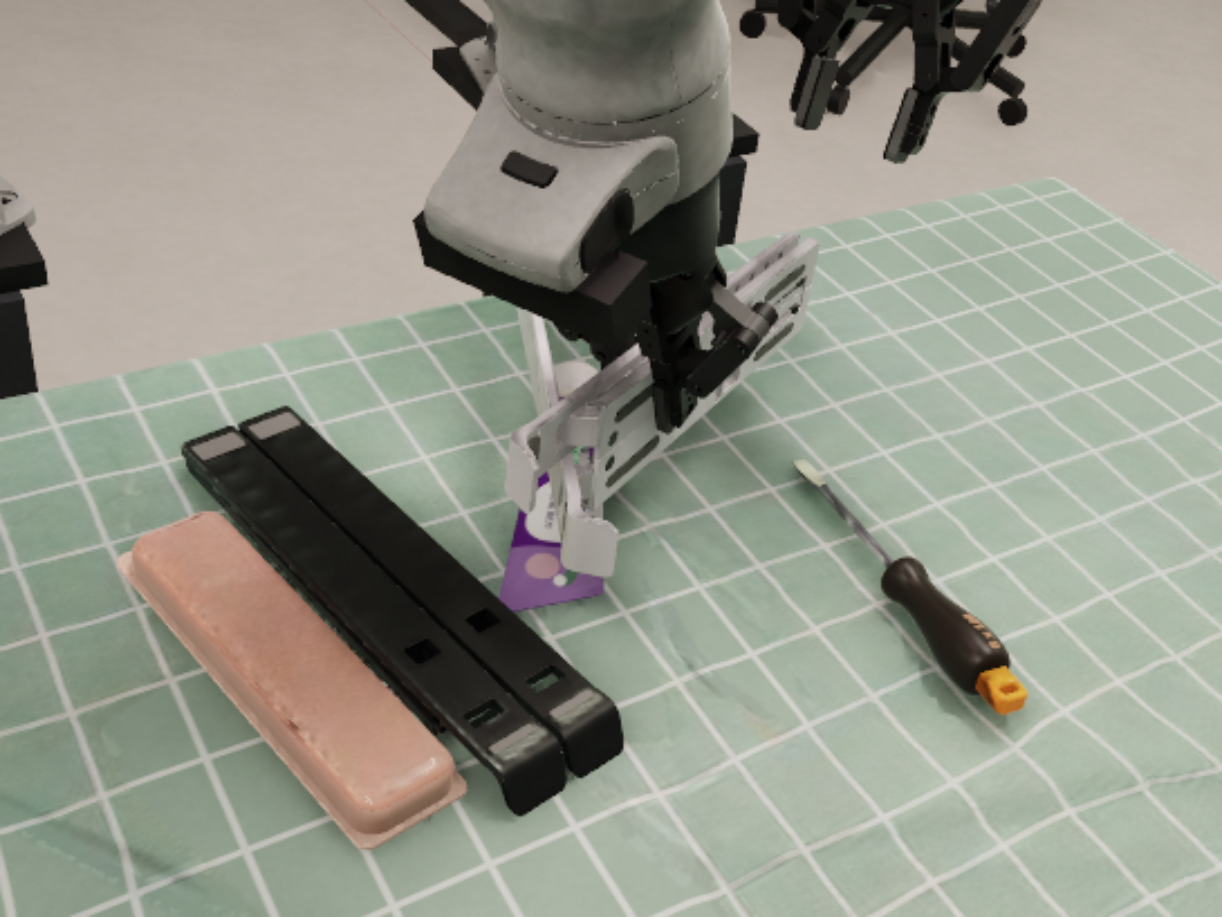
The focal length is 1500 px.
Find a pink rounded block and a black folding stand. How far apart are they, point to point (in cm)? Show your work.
Pink rounded block: pixel (301, 671), depth ~ 63.0 cm
Black folding stand: pixel (420, 644), depth ~ 66.0 cm
Difference across the image ~ 4.3 cm
Depth difference = 66.0 - 63.0 = 3.0 cm
Total distance = sqrt(difference across the image**2 + depth difference**2) = sqrt(4.3**2 + 3.0**2) = 5.2 cm
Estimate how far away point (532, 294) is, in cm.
56.6
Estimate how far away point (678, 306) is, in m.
0.643
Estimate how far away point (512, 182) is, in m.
0.544
